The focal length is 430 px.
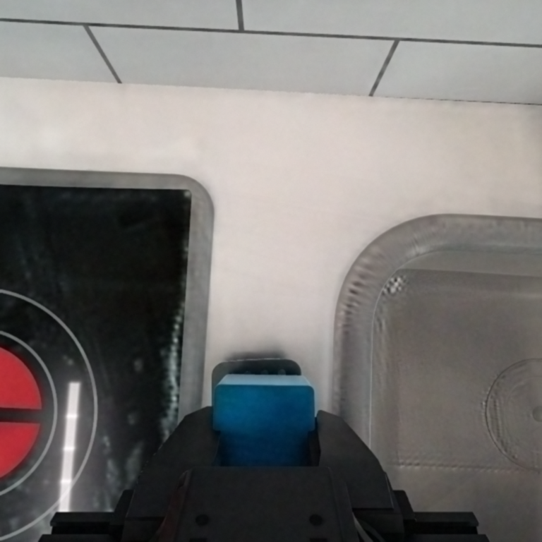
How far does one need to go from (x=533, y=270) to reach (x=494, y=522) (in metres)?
0.131

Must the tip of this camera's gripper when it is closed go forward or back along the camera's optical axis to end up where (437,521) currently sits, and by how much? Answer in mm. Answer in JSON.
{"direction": "back", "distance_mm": 42}

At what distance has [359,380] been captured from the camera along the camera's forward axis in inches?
6.25

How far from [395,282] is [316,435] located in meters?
0.130

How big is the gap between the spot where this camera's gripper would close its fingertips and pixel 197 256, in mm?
67

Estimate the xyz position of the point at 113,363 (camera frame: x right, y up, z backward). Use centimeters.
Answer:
(-5.8, -3.4, -15.9)

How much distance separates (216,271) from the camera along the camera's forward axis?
0.167 meters

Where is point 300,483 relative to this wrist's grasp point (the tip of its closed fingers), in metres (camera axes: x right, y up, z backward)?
(0.007, 0.020, 0.073)

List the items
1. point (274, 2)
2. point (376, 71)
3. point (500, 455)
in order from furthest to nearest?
point (500, 455), point (376, 71), point (274, 2)

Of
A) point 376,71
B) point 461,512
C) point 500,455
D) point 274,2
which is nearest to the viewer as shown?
point 461,512

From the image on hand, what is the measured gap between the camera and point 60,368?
6.24 inches

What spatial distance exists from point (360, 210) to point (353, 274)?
0.026 metres

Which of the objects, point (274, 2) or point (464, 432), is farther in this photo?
point (464, 432)

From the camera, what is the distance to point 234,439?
0.122 m

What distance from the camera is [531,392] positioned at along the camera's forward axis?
230 millimetres

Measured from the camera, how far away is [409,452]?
0.226 m

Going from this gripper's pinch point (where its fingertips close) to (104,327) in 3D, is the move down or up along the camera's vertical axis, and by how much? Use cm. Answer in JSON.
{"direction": "up", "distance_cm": 3.2}

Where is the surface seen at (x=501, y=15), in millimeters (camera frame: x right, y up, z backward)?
(67, 74, -125)

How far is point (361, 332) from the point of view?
16.0cm

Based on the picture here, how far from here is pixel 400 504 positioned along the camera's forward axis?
0.100m

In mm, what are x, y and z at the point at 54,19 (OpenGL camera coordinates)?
(-68, 79, -136)

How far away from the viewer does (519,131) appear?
174 millimetres

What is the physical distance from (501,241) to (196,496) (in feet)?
0.482

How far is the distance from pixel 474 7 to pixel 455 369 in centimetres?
17.1

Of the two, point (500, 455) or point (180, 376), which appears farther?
point (500, 455)

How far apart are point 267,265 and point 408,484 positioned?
0.478ft

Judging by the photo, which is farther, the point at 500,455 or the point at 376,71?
the point at 500,455
